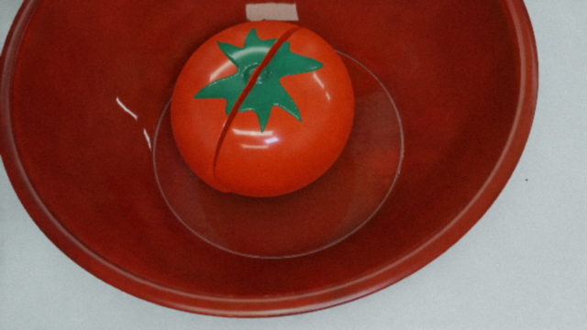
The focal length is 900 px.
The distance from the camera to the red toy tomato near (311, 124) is 273 mm.
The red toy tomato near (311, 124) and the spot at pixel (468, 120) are 54 mm apart.
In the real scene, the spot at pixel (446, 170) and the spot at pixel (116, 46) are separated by 123 mm, point to point.
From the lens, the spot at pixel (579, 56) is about 331 mm away.
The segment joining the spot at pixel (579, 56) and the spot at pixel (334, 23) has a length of 90 mm.
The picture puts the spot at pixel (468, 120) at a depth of 292 mm.
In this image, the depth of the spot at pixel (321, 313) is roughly 291 mm.
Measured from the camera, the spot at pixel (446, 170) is 291 mm away.
